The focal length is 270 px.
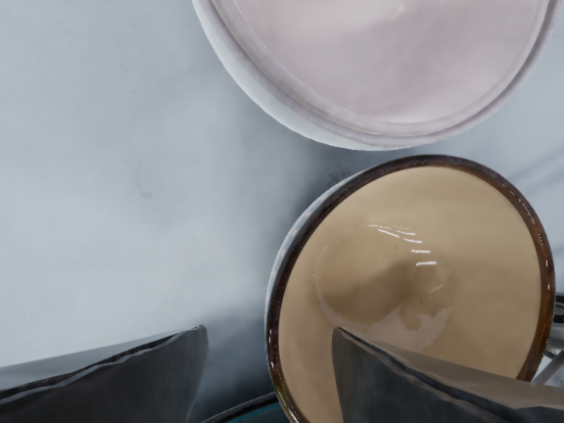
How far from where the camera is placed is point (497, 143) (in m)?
0.162

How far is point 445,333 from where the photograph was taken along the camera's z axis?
0.133 m

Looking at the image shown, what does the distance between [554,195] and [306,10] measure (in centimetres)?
19.3

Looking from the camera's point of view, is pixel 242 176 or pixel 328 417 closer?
pixel 328 417

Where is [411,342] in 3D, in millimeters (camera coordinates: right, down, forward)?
(66, 66, 137)

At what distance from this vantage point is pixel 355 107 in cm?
11.3

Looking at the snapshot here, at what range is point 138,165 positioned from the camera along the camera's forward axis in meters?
0.125

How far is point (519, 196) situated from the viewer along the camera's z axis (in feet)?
0.310

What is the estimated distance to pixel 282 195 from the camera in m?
0.140

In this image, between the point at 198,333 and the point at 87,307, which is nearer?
the point at 198,333

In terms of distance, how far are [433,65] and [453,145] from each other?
6.2 cm

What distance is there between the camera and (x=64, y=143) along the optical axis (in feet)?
0.391

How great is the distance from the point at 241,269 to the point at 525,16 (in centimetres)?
14.6

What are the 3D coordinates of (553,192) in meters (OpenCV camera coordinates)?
(0.177, -0.013, 0.174)

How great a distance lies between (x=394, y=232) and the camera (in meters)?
0.141

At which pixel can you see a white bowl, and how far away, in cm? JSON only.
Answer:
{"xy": [246, 71], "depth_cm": 7.0}

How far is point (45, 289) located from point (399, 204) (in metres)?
0.165

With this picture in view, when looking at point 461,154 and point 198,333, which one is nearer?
point 198,333
